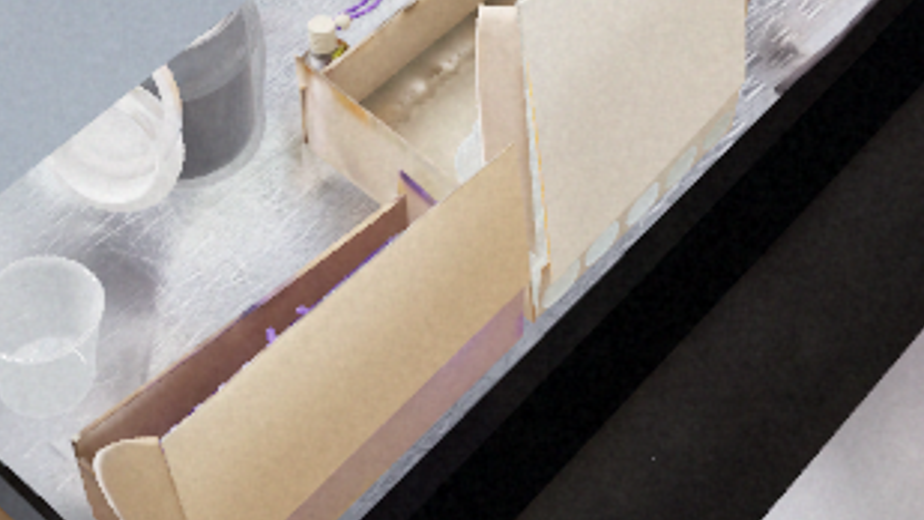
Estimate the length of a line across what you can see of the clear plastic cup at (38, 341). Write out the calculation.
Actual span: about 9.6 cm
Edge pixels: (38, 257), (38, 417)
Span in the image = 417 - 257 = 160 px
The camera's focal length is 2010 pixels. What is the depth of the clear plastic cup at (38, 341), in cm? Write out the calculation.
Depth = focal length * actual span / span in the image = 2010 * 9.6 / 160 = 120.6 cm
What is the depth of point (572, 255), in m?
1.23
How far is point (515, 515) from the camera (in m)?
1.60
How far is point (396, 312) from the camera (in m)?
1.11
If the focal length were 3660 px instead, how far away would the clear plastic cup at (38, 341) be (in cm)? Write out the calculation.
Depth = focal length * actual span / span in the image = 3660 * 9.6 / 160 = 219.6 cm
